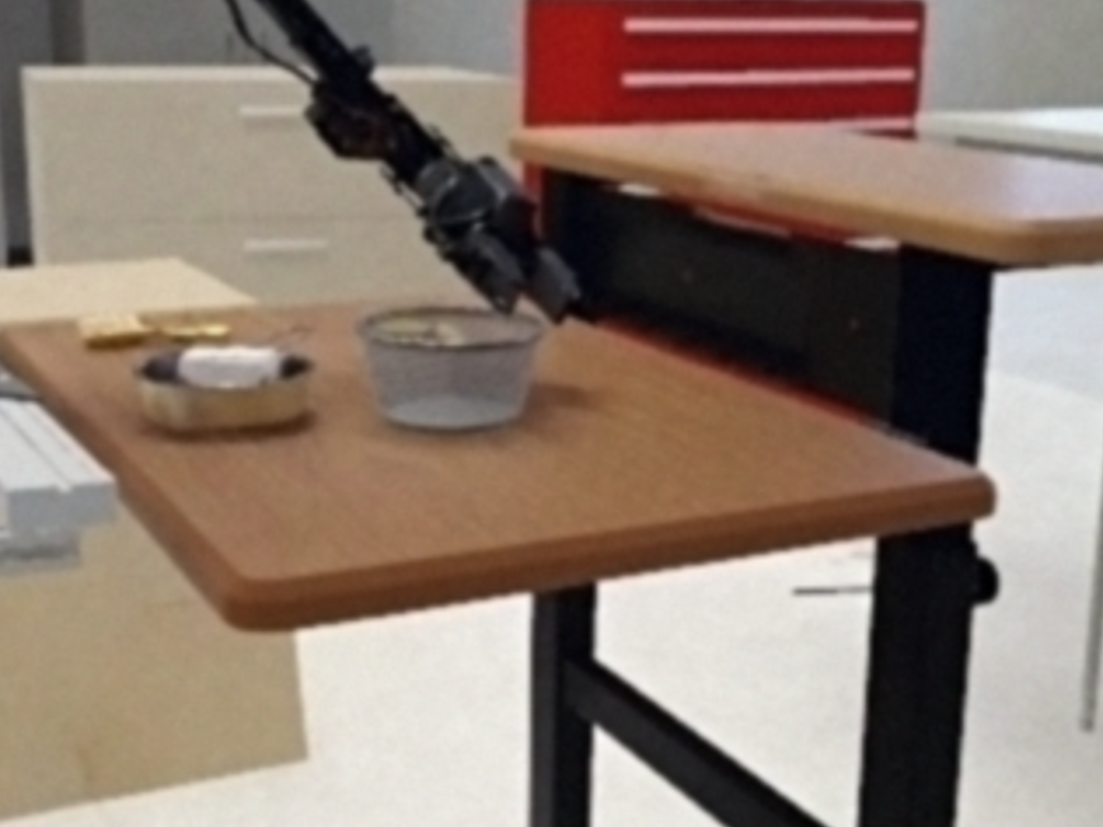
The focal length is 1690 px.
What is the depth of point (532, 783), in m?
1.459
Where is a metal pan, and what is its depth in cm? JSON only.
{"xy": [197, 413], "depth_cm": 93.7}
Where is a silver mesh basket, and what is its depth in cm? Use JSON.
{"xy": [476, 354], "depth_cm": 92.8}
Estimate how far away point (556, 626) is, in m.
1.386
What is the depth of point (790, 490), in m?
0.853
